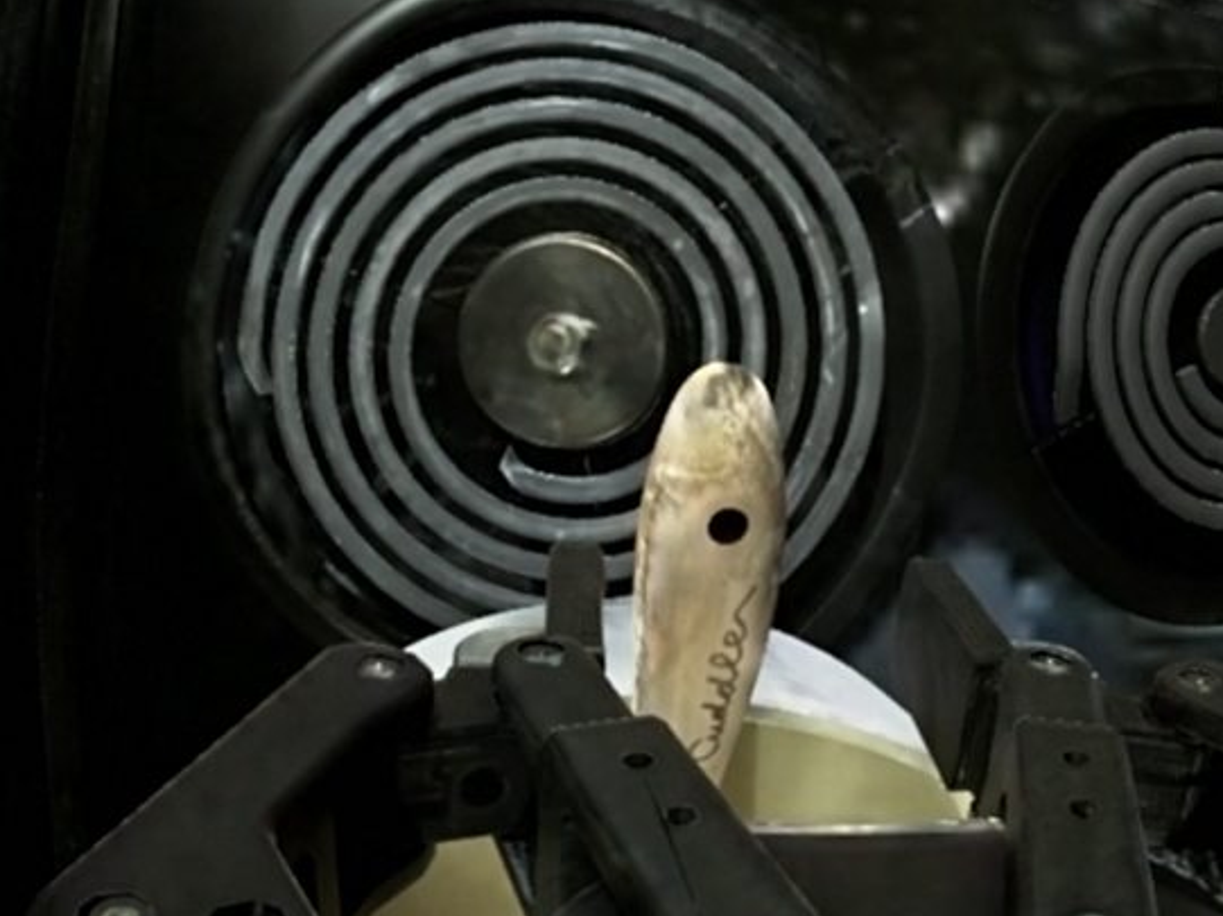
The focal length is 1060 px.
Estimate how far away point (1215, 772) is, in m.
0.118
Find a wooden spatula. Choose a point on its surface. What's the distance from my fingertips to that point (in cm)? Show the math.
Where the fingertips would meet: at (749, 601), depth ≈ 16.8 cm
Wooden spatula: at (708, 659), depth ≈ 16.5 cm
Forward = object depth − fingertip depth = 16.5 − 16.8 = -0.3 cm
Right of the fingertips ≈ -0.7 cm
Down from the fingertips ≈ 0.9 cm
Straight-line distance = √(forward² + right² + down²) = √((-0.3)² + (-0.7)² + 0.9²) = 1.2 cm
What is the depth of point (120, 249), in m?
0.298
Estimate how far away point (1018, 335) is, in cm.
33.1
